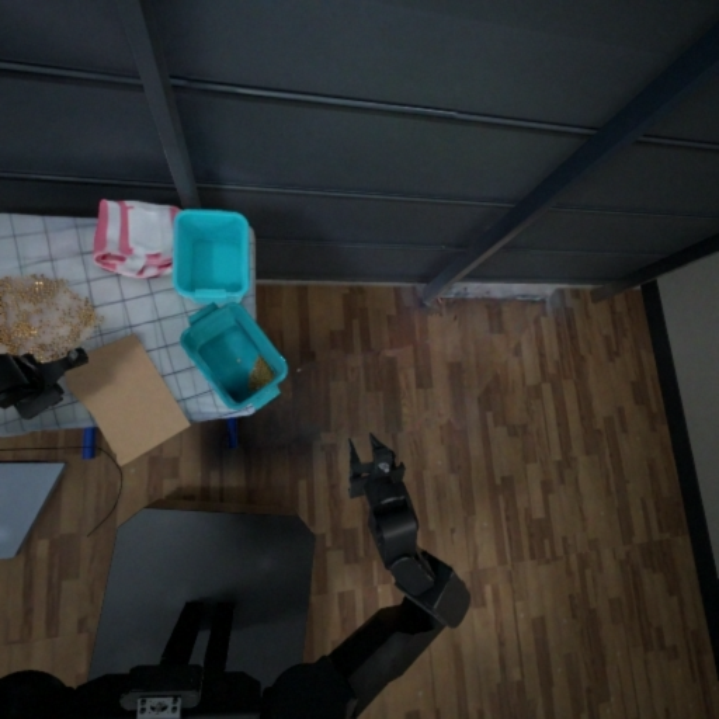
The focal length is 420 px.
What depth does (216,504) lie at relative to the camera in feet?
4.888

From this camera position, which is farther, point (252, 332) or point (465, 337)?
point (465, 337)

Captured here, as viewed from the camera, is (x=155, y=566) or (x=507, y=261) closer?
(x=155, y=566)

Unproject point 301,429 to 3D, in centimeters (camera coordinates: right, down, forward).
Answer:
(-23.3, 27.8, 169.6)

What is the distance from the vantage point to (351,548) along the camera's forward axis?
165.5 cm

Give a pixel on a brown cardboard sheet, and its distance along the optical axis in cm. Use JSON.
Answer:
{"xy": [146, 420], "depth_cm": 87.6}

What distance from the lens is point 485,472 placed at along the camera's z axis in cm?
184.0

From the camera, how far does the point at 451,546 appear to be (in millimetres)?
1745

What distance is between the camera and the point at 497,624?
172.9 centimetres

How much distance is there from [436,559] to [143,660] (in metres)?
1.002

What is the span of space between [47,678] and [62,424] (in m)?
0.429

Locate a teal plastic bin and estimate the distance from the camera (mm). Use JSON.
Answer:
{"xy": [212, 266], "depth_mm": 969}

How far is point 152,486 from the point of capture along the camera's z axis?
1537 mm

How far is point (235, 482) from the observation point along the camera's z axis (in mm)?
1603

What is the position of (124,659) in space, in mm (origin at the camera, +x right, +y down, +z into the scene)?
(-679, 866, 1223)

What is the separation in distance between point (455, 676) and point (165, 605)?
114.7 cm

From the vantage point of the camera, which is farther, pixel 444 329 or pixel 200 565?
pixel 444 329

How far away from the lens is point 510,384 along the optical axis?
6.396 ft

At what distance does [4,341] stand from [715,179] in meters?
1.797
